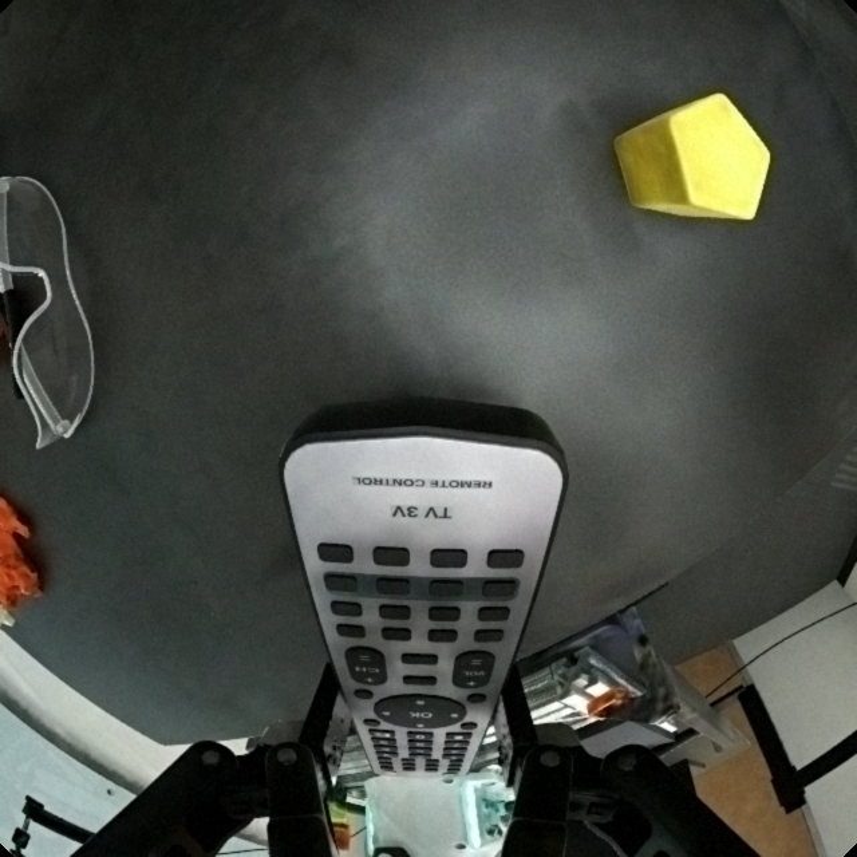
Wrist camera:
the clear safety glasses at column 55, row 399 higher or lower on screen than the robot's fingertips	Higher
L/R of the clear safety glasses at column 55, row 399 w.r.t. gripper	Left
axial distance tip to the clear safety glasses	2.0 cm
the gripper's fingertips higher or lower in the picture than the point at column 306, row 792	Higher
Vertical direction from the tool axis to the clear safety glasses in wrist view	Up
